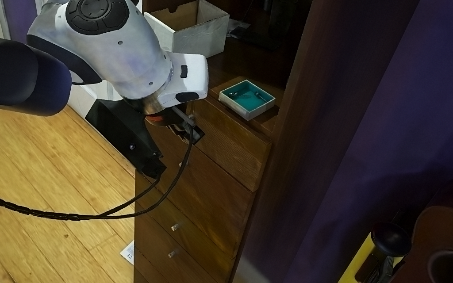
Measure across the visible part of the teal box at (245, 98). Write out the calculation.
Physical size ≈ 7.6 cm
Edge pixels: (230, 87), (264, 111)
Size in the image = sqrt((264 - 230)^2 + (111 - 87)^2) = 42 px
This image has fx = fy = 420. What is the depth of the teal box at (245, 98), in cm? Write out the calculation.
Depth = focal length * physical size / size in the image = 420 * 7.6 / 42 = 76.0 cm
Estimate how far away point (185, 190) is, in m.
0.943
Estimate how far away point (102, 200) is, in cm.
190.0
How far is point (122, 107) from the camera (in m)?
0.617
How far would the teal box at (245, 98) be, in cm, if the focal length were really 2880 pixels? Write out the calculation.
Depth = focal length * physical size / size in the image = 2880 * 7.6 / 42 = 521.1 cm
